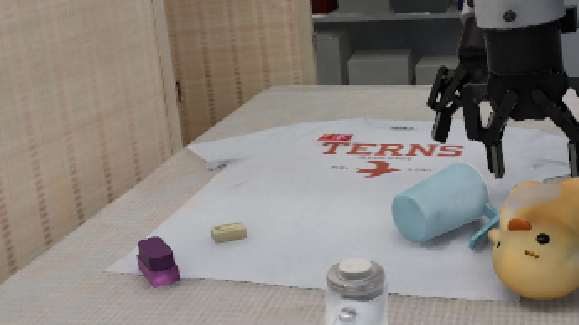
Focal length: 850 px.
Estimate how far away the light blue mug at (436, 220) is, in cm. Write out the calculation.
Real size ≈ 11.9 cm
Endpoints: (406, 238), (488, 190)
Size in the image = sqrt((488 - 406)^2 + (238 - 190)^2) = 95 px
Distance from the camera = focal length * real size / size in the image = 850 * 11.9 / 95 = 106.5 cm
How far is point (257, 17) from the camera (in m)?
1.944
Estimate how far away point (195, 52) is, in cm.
197.3
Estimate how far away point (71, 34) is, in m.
1.339
